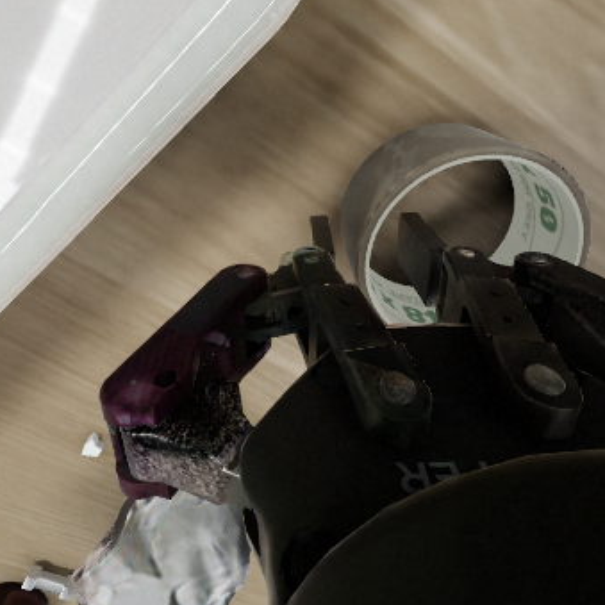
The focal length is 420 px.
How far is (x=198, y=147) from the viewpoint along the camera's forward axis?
0.554 ft

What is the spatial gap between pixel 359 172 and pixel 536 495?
0.493 ft

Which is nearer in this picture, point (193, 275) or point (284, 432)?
point (284, 432)

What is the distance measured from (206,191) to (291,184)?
39mm

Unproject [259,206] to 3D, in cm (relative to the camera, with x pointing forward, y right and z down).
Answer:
(18.5, -2.0, -4.7)

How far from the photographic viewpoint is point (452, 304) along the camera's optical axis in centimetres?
11.9

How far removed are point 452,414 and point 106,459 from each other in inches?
9.78

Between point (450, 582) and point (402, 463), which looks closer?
point (450, 582)

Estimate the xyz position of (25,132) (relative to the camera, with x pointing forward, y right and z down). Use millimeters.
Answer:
(160, -116, -72)

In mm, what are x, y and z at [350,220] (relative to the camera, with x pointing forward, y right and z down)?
(165, 19, -35)

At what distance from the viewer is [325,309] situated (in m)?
0.098

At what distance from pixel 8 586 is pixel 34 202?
0.358 metres

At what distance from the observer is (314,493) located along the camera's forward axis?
2.72 inches

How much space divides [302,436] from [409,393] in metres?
0.020

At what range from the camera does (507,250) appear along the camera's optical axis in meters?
0.196

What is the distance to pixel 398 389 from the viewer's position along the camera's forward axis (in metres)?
0.075

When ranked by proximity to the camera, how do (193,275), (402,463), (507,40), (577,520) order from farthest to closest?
1. (193,275)
2. (507,40)
3. (402,463)
4. (577,520)

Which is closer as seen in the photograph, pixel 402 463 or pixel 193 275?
pixel 402 463

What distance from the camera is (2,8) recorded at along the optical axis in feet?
0.439

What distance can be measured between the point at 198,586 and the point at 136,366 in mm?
213

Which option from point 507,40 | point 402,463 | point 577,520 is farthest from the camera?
point 507,40

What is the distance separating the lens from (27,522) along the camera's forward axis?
0.981ft

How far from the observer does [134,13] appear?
5.39 inches
